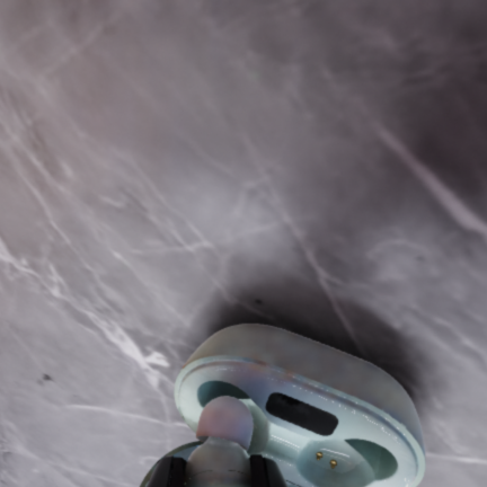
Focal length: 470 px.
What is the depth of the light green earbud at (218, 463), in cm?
9.7
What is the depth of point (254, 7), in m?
0.077
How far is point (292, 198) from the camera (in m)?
0.094
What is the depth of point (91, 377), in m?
0.158
